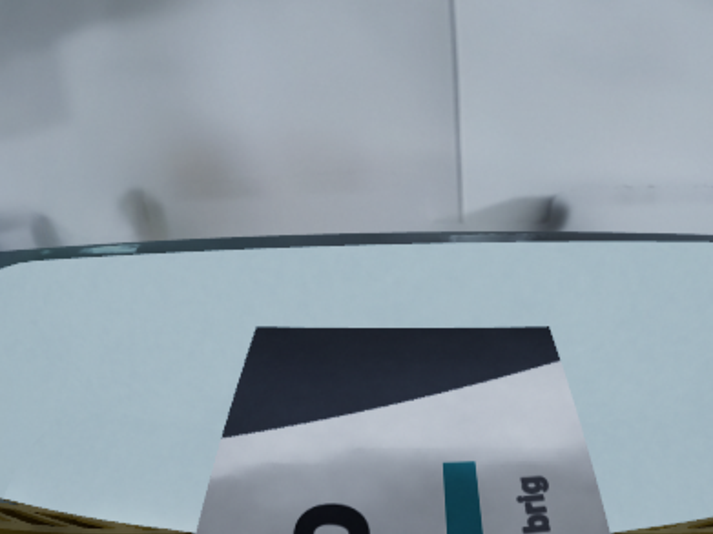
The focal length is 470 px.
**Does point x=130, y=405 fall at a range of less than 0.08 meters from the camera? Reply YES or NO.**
NO

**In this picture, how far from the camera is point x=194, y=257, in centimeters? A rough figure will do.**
approx. 13 centimeters

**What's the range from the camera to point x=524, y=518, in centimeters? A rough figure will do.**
approx. 7 centimeters

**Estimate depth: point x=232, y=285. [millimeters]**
approx. 131 millimeters

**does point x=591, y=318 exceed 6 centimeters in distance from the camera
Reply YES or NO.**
YES

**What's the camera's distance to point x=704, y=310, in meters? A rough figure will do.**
approx. 0.12 meters

